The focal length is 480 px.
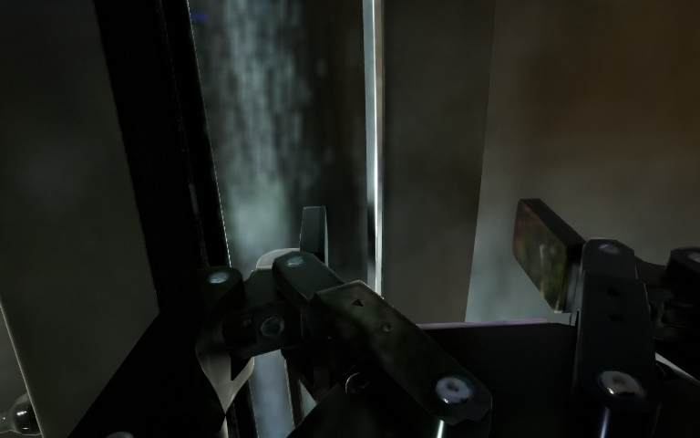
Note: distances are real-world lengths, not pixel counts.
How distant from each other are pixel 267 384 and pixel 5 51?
136mm

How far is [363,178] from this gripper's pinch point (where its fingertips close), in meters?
0.03

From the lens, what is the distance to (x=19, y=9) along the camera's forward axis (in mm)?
118

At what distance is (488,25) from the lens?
0.431 feet

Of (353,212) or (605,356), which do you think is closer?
(605,356)

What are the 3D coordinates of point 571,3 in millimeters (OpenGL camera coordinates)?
(97, 94, -209)

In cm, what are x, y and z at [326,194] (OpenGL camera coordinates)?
(-0.9, 0.9, -17.8)

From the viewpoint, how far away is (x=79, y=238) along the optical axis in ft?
0.45

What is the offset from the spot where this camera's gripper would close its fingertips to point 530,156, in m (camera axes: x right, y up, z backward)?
(0.060, 0.030, -0.049)

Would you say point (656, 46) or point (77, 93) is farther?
point (656, 46)

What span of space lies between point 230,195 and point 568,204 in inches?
6.64

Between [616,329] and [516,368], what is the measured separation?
0.02m

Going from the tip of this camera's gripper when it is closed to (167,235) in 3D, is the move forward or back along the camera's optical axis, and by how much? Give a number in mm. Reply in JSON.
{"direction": "forward", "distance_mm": 37}

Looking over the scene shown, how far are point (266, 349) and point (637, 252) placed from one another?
24.5cm

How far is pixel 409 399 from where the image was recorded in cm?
7.1

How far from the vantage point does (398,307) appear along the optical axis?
15.3cm

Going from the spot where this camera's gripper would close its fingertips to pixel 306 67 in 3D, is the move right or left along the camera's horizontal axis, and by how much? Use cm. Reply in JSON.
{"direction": "left", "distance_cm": 3.8}

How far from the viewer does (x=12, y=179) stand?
125 mm

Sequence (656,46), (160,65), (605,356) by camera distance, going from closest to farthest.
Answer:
(605,356)
(160,65)
(656,46)

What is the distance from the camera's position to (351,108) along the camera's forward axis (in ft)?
0.57

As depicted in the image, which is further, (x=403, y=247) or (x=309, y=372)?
(x=403, y=247)

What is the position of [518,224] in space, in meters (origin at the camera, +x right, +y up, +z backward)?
(0.057, -0.002, -0.162)

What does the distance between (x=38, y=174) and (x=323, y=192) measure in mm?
88

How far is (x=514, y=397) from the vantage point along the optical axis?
7.9 centimetres

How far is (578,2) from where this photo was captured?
0.21m

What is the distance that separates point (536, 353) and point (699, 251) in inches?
2.42

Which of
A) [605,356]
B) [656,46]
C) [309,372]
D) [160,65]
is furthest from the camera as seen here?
[656,46]
